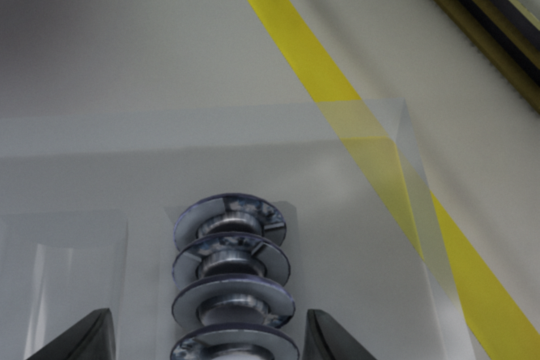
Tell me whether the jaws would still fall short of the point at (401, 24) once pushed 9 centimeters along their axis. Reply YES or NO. YES.
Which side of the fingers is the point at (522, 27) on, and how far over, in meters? Right: 0.112 meters.
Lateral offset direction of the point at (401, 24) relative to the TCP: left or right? Right.
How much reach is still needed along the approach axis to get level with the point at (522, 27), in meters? 0.108 meters.
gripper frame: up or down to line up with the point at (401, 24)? Up.
